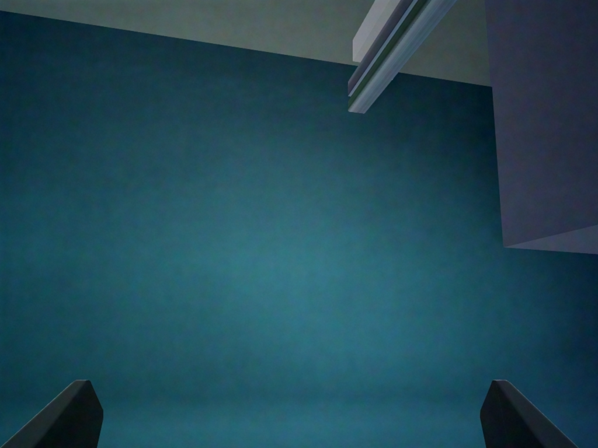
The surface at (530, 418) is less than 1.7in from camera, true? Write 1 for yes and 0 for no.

0

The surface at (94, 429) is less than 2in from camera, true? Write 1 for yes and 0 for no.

0

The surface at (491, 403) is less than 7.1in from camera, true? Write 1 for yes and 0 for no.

1

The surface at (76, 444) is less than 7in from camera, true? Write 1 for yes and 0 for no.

1

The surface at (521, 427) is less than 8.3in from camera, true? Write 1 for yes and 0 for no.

1

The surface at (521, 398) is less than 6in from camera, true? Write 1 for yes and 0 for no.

1

